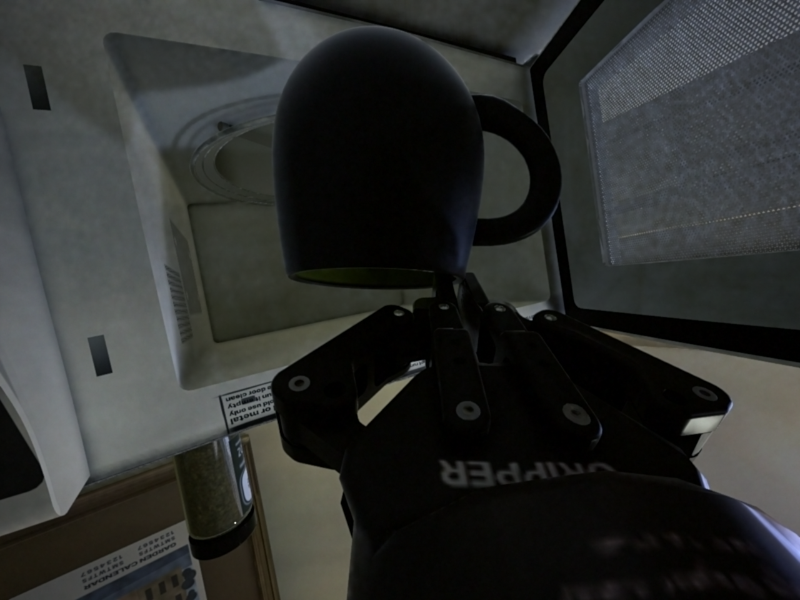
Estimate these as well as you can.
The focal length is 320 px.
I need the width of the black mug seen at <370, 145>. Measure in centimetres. 13.2
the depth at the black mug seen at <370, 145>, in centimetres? 11.5
